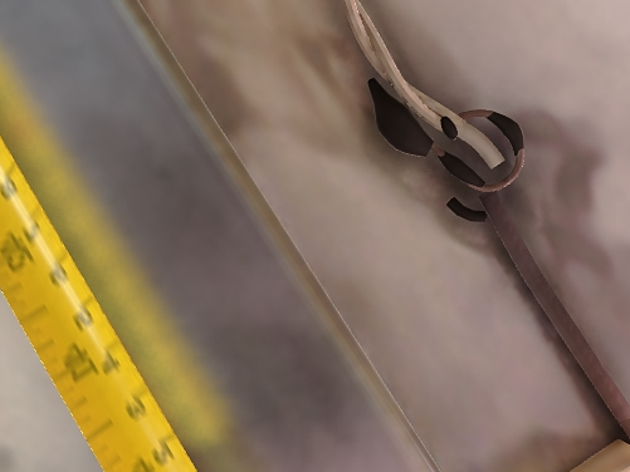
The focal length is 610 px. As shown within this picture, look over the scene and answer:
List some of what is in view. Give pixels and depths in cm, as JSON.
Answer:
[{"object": "cream twisted cord", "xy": [361, 30], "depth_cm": 19.4}, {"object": "black cable connector", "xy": [413, 134], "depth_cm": 19.1}, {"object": "yellow measuring tape", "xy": [8, 215], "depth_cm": 11.9}]

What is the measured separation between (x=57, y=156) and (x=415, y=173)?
11.6 cm

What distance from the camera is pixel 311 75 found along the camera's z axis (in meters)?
0.21

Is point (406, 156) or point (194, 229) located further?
point (406, 156)

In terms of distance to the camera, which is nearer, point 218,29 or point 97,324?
point 97,324

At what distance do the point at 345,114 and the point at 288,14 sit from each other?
0.04 meters

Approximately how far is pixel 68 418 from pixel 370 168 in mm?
130

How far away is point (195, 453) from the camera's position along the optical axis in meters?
0.13

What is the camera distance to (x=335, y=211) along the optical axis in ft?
0.67

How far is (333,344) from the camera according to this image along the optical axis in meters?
0.13

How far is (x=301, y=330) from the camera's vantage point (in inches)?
5.28

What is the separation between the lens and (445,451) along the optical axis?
0.662 ft

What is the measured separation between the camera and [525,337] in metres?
0.20

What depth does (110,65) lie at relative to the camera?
135mm

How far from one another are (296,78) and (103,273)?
10.4 centimetres

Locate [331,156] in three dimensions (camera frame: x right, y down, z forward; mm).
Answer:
(5, -27, 205)

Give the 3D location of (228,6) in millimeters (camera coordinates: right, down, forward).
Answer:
(-30, -78, 206)
